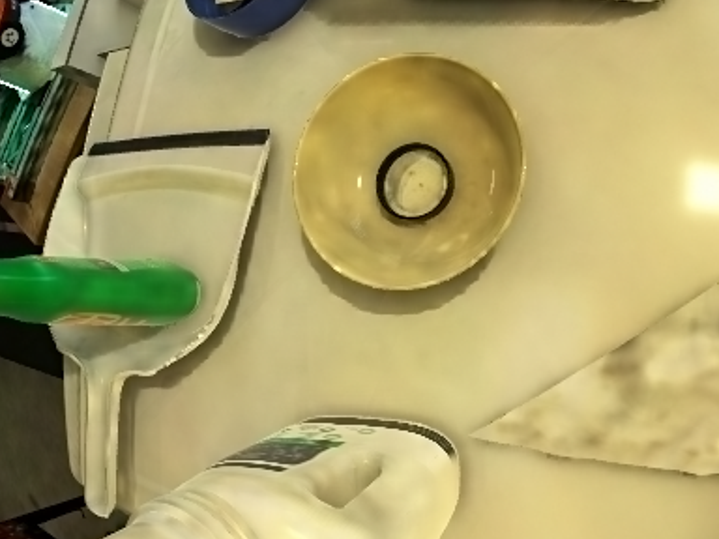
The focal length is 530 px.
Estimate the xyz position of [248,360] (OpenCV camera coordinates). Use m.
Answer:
(-0.086, 0.068, 0.398)

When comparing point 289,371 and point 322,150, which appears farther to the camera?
point 289,371

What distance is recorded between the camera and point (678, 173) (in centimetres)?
28.0

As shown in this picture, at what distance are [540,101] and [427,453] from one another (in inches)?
9.07

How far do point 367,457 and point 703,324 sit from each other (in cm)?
21.0

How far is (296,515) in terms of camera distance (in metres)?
0.197

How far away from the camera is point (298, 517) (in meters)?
0.197

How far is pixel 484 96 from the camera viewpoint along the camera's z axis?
0.983ft

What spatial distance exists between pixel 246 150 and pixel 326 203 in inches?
3.96

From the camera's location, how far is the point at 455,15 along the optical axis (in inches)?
13.67

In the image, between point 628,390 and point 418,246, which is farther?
point 418,246

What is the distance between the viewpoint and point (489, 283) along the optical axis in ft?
1.069

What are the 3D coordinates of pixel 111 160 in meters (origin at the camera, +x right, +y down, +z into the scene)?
(-0.240, -0.107, 0.468)

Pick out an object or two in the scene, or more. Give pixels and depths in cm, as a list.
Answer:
- white dustpan [148,218]: 44.7 cm
- green spray bottle [117,291]: 34.9 cm
- beige bowl [337,150]: 35.0 cm
- white bottle [397,491]: 24.2 cm

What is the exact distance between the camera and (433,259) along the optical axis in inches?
12.79

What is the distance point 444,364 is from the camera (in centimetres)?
33.4

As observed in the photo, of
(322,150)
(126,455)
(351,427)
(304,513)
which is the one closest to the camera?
(304,513)
